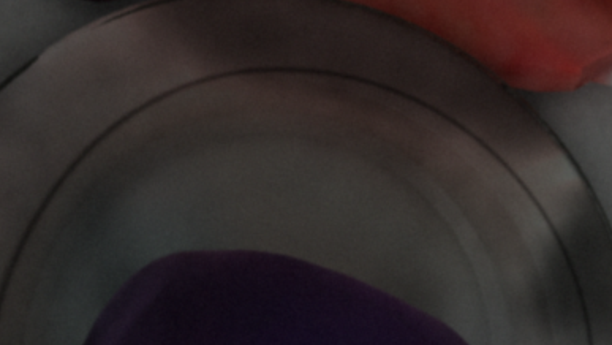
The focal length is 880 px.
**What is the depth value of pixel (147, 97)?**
188 mm.

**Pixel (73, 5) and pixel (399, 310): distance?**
115 mm.

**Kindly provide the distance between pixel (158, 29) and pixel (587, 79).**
110 mm.

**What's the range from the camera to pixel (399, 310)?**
129 mm.

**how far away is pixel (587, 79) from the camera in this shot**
226 mm.

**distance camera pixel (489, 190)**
202 mm.

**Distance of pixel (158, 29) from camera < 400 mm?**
Yes.

